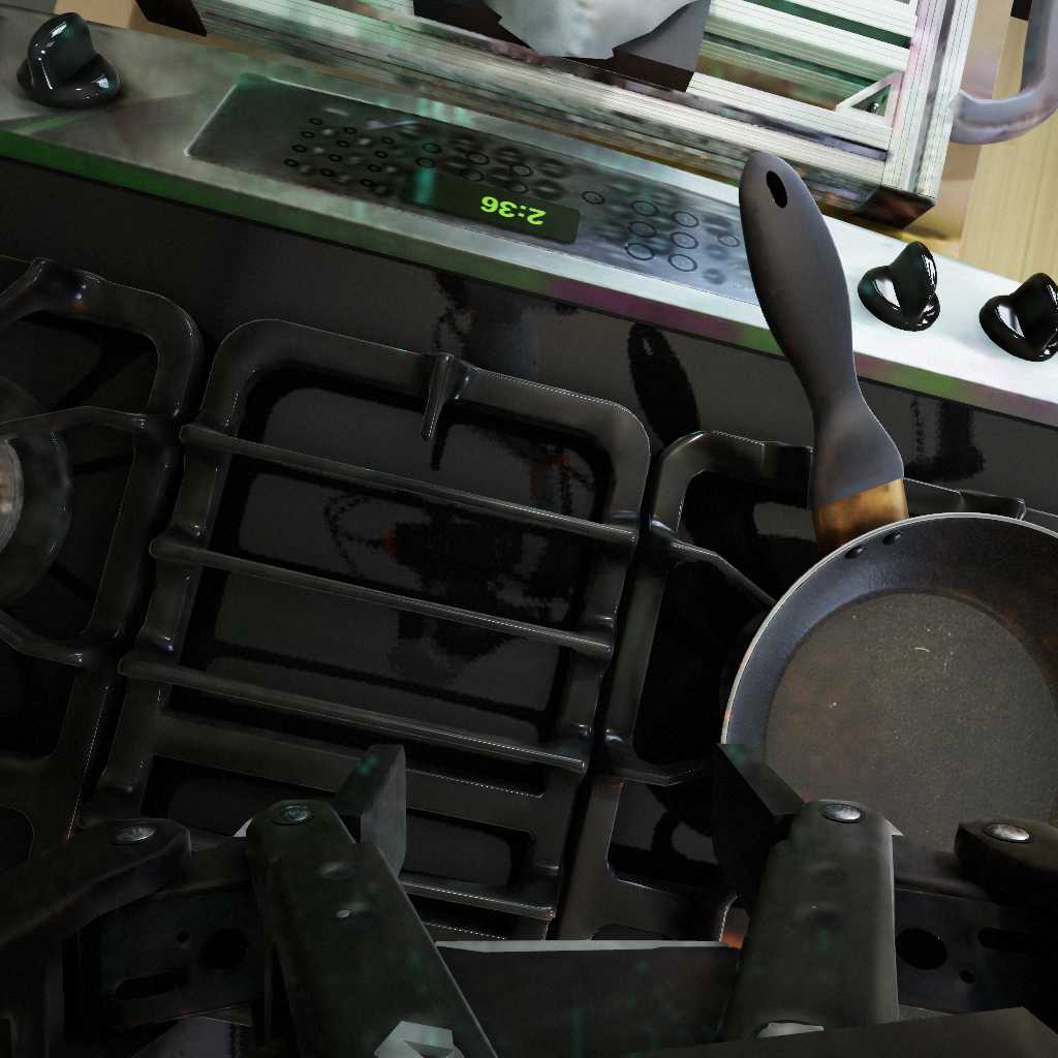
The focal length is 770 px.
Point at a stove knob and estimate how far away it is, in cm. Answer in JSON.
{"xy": [64, 62], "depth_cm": 38.2}
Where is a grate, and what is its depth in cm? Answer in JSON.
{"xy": [572, 744], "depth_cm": 34.4}
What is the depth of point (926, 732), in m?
0.336
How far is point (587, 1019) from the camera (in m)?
0.065
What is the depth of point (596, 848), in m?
0.354
